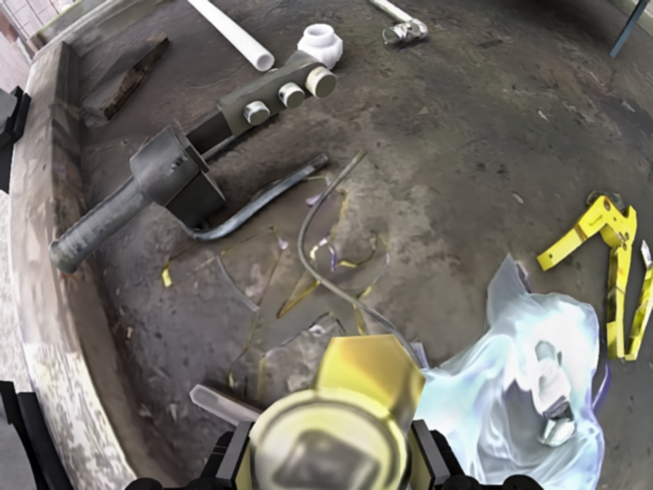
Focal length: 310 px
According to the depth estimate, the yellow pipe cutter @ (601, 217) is 297 mm from the camera.
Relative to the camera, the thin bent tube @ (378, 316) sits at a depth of 267 mm.
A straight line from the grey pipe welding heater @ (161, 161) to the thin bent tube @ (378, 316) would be 230 mm long.
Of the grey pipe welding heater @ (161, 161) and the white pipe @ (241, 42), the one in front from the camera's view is the grey pipe welding heater.
